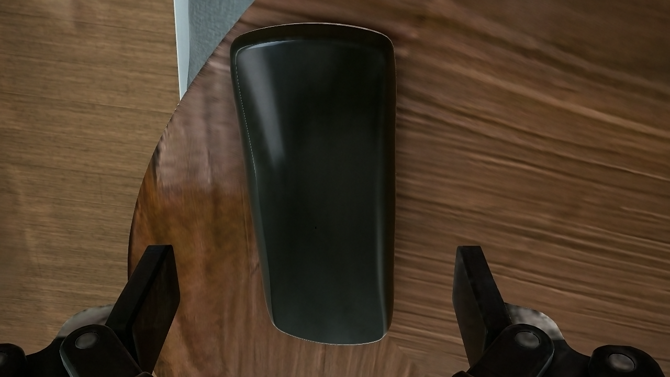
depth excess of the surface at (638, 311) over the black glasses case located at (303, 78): 0.091 m
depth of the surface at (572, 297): 0.287 m
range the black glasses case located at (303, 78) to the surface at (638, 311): 0.216 m
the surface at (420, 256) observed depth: 0.278 m
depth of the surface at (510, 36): 0.212 m
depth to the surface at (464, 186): 0.252 m
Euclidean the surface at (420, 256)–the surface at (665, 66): 0.132 m
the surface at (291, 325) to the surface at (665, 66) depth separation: 0.056 m
